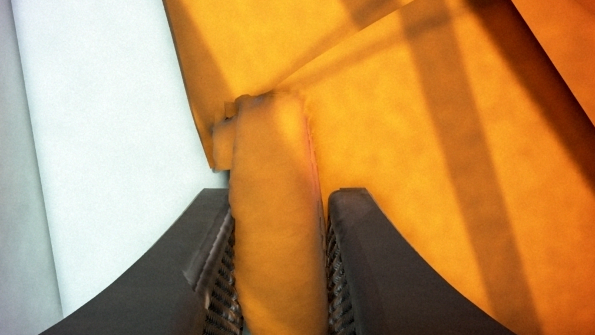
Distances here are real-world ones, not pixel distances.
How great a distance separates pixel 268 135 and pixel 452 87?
0.096 feet

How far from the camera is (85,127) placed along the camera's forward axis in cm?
11.6

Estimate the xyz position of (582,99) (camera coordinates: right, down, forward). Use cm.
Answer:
(3.9, -0.9, 9.3)

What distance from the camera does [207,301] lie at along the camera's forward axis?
79mm

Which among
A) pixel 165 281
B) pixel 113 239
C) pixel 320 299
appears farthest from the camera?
pixel 113 239

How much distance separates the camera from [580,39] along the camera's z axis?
0.090 m

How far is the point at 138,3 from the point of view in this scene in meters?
0.109

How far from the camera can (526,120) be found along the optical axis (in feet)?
0.345

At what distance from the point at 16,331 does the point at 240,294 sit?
40 millimetres

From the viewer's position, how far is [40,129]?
117mm

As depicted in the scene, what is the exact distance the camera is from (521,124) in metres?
0.105

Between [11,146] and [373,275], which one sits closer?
[373,275]

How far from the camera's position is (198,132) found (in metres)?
0.111

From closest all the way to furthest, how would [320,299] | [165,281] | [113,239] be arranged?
[165,281] < [320,299] < [113,239]

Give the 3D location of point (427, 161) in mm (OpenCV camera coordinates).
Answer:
(20, -1, 108)

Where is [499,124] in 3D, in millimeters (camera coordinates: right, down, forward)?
(31, -7, 106)

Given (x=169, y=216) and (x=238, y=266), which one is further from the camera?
(x=169, y=216)

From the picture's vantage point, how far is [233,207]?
9.7cm

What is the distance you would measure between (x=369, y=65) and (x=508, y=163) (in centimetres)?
2.7

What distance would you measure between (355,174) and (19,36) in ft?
0.193

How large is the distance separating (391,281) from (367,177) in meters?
0.034
